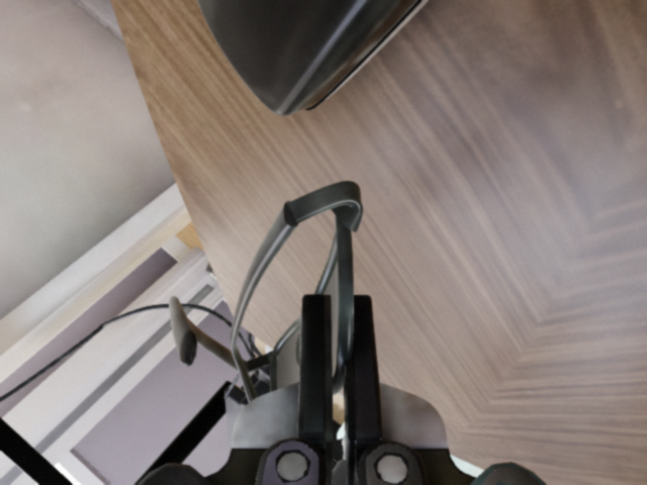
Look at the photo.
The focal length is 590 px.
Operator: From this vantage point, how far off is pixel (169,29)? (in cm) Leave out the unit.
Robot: 24.9
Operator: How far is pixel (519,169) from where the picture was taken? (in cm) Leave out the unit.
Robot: 18.5
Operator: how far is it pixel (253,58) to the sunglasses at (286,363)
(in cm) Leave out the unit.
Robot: 11.4
